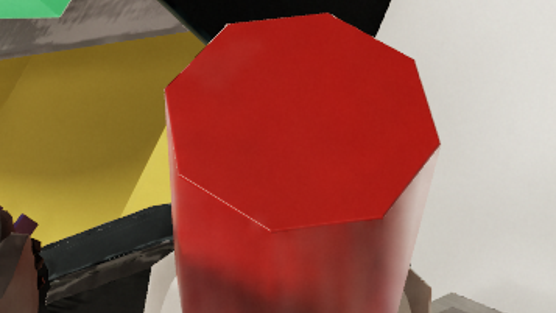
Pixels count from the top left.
Weighing pixel (89,80) against the cap at (260,133) for camera distance, the nearer is the cap at (260,133).
The depth offset of pixel (63,151) relative to pixel (324,116) is 0.34 meters.
Along the camera's viewing axis, pixel (242,47) is 0.10 meters out.
